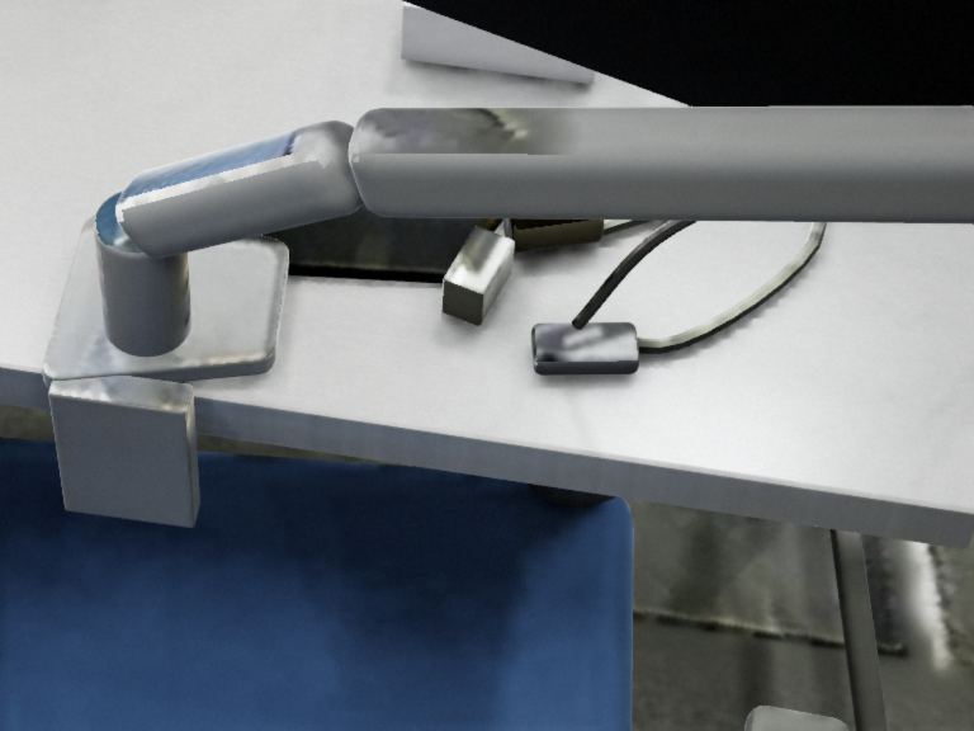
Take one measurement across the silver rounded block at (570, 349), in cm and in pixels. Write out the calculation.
Physical size ≈ 4.7 cm
Edges: (531, 349), (637, 349)
Size in the image = 637 − 531 = 106 px
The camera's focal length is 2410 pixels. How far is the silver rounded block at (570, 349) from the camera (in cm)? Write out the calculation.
Distance = focal length × physical size ÷ size in the image = 2410 × 4.7 ÷ 106 = 106.9 cm
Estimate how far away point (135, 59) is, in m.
1.162
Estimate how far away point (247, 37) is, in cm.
117.5
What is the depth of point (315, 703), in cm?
128.3
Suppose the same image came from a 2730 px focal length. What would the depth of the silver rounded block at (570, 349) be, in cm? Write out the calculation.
Distance = focal length × physical size ÷ size in the image = 2730 × 4.7 ÷ 106 = 121.0 cm
